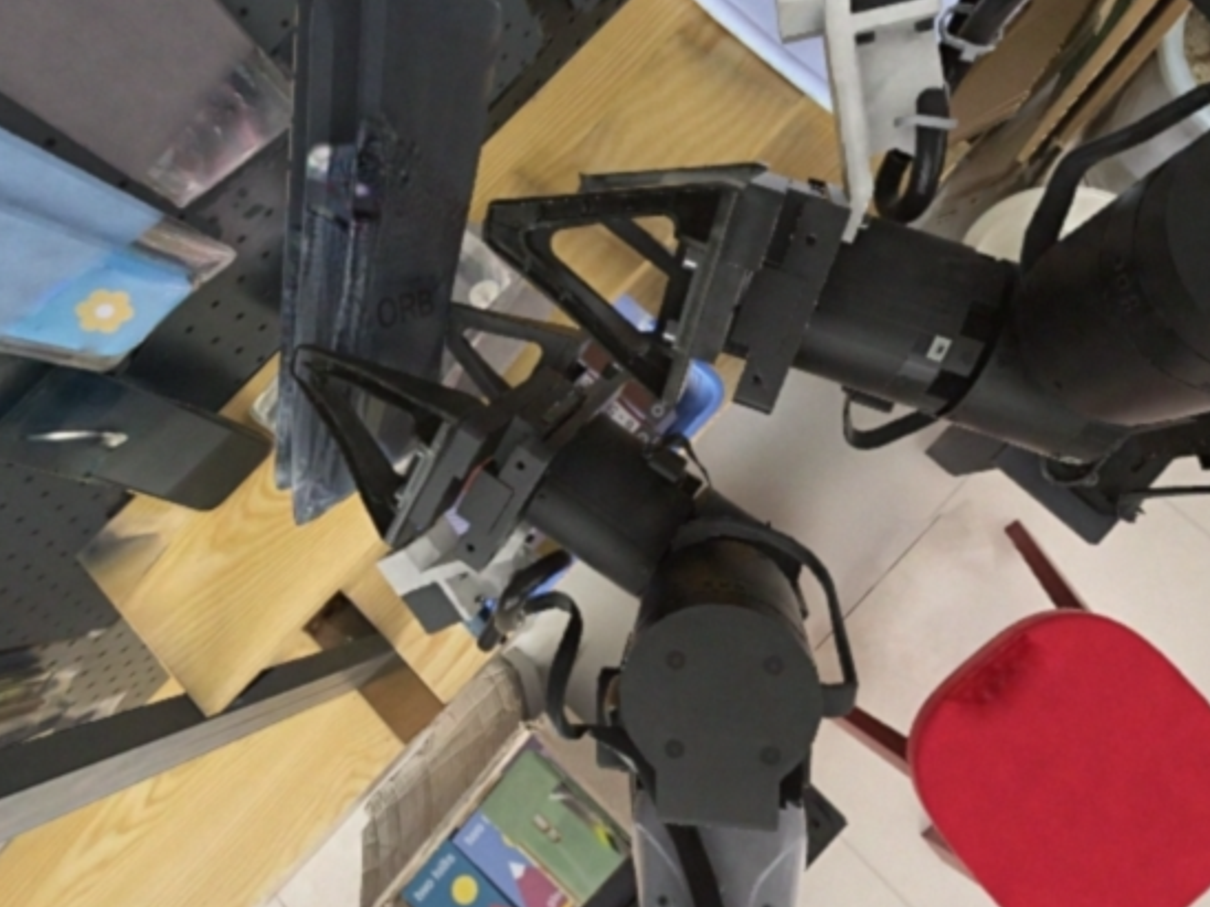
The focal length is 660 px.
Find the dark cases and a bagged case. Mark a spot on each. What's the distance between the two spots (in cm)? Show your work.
Dark cases: pixel (354, 69), depth ≈ 21.2 cm
Bagged case: pixel (122, 56), depth ≈ 30.5 cm
Offset in the image plane ≈ 16.0 cm
Depth offset = 30.5 - 21.2 = 9.3 cm
Distance = sqrt(offset in the image plane^2 + depth offset^2) = sqrt(16.0^2 + 9.3^2) = 18.5 cm
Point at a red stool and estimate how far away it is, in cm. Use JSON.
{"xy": [1120, 744], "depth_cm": 59.7}
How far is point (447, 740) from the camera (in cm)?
85.8
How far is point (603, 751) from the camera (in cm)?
27.8
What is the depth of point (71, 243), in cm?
32.1
